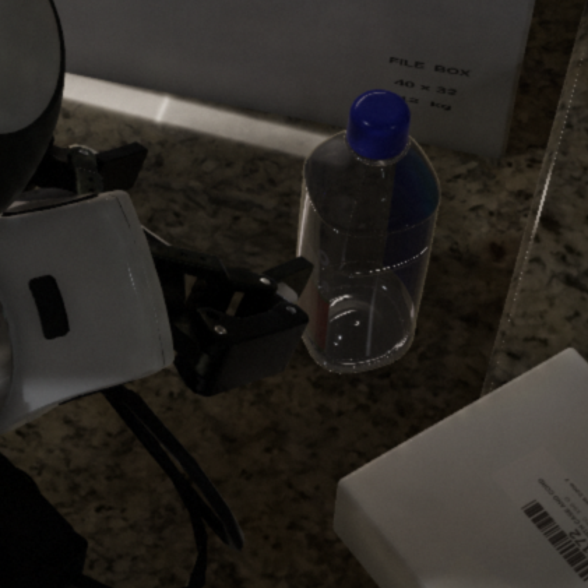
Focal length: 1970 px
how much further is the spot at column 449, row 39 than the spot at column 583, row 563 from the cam Approximately 26.9cm
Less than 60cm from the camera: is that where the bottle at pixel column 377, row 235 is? No
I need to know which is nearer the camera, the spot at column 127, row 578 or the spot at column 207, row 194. The spot at column 127, row 578
